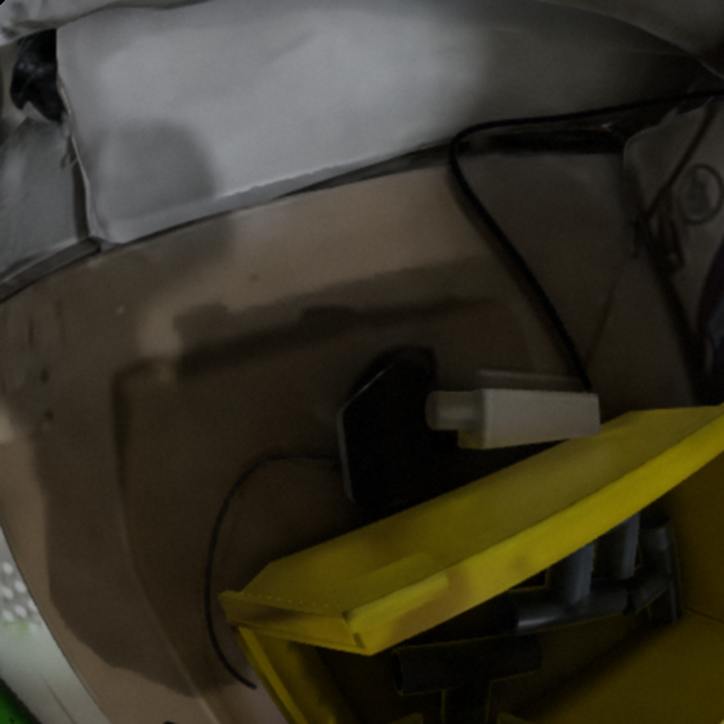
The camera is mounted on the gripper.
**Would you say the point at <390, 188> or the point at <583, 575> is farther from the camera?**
The point at <390, 188>.

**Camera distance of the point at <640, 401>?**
19.4 cm.

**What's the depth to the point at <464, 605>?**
7.4 cm.

